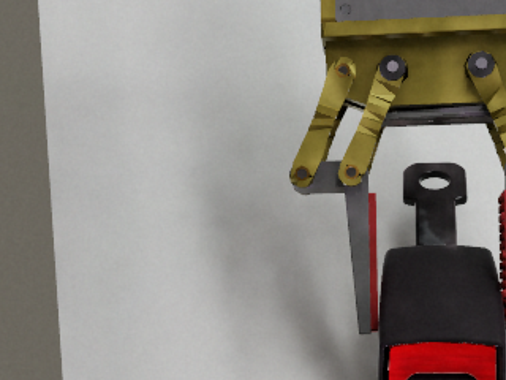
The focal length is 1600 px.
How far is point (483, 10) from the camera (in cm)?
63.1
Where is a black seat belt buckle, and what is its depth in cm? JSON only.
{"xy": [424, 315], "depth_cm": 63.1}
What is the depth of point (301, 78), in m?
0.86
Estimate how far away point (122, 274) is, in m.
0.75
